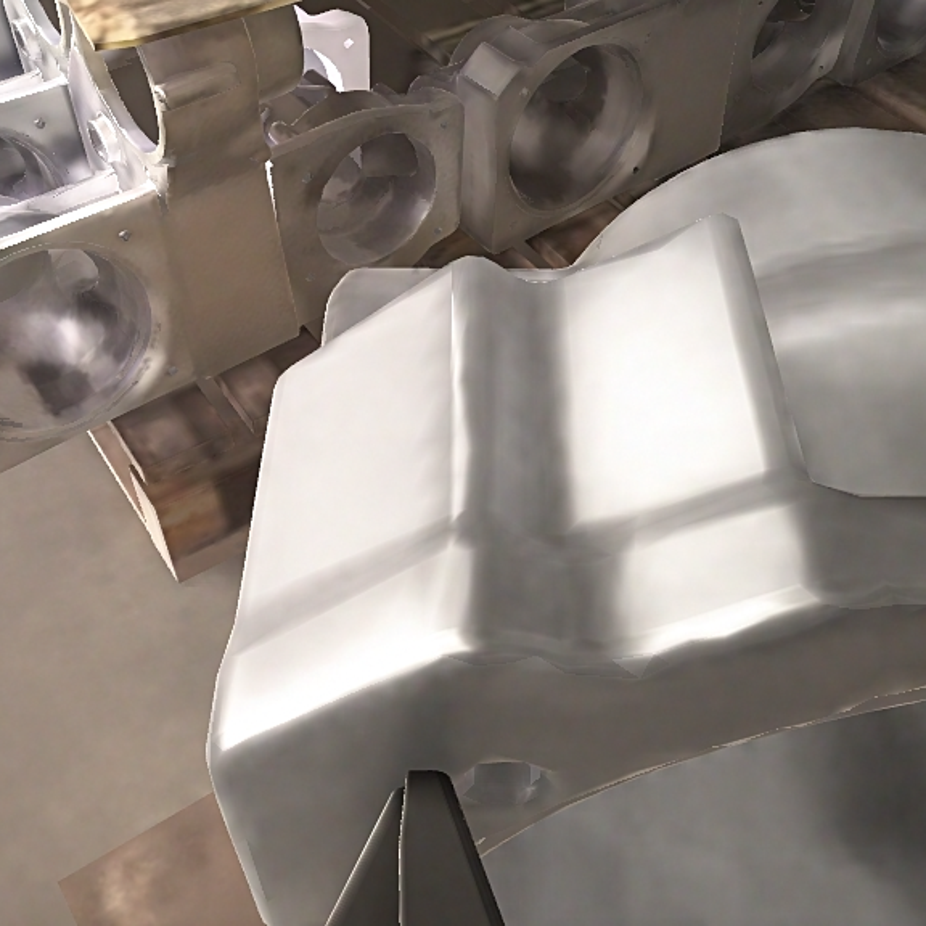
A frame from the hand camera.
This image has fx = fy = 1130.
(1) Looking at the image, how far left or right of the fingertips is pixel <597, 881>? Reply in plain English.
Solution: It comes to 0.030m to the right.
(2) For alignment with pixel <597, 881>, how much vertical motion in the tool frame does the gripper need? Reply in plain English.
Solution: Moving 0.092m down aligns it.
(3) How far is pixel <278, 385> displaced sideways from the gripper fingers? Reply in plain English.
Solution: 0.018m to the left, more or less.
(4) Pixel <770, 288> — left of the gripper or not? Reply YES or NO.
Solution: NO.
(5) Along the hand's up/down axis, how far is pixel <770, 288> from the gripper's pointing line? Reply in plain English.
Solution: 0.030m up in the wrist view.
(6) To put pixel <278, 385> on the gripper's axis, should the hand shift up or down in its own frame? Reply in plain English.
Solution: The gripper should go up.
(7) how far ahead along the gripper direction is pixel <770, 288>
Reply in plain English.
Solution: 0.064m from the fingertips.
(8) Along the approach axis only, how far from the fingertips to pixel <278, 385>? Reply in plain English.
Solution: Pixel <278, 385> is 0.044m ahead.
